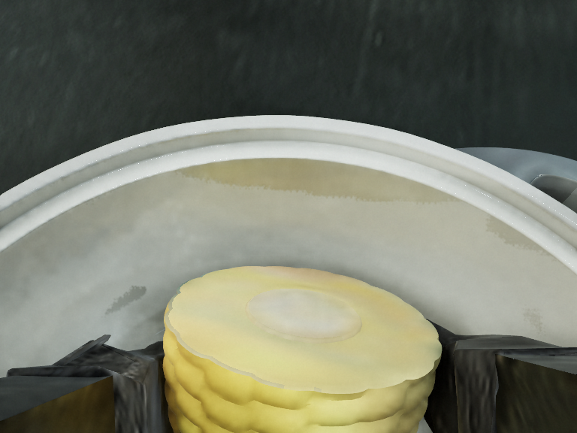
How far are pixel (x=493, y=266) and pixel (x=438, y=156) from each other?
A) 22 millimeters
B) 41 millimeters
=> A
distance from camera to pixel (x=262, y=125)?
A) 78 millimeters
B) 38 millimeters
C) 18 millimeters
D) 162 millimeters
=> A
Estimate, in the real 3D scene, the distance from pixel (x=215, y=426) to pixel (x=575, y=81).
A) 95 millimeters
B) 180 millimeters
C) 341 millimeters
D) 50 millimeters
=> B
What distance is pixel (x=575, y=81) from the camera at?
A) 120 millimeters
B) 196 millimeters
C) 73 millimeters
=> B
